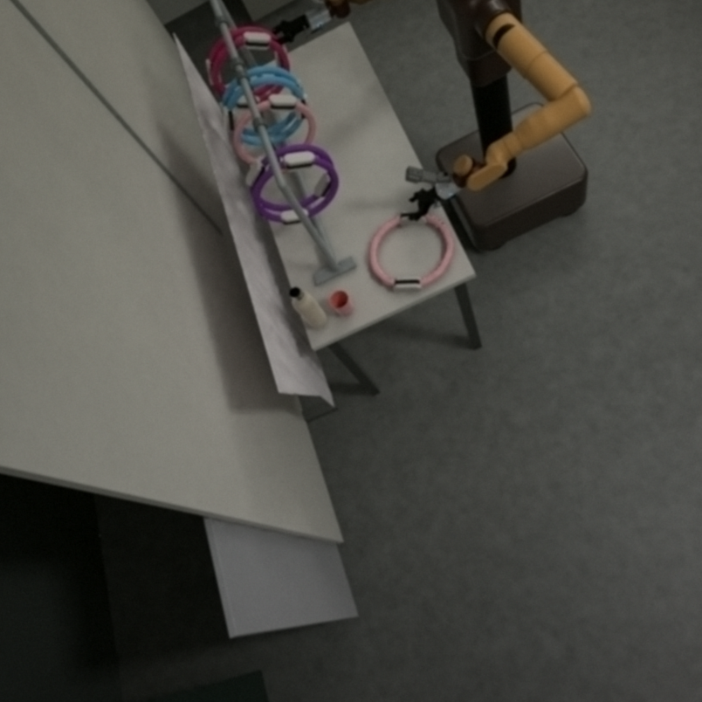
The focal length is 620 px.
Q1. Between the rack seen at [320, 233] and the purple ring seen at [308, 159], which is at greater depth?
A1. the rack

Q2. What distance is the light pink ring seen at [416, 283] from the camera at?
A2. 1.97 m

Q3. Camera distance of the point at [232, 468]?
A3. 1.74 m

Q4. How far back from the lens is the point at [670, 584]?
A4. 2.14 m

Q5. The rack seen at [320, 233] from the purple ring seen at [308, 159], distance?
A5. 0.35 m

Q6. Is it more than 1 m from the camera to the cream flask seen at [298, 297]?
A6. yes

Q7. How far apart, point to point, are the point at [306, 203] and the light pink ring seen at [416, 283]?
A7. 0.47 m

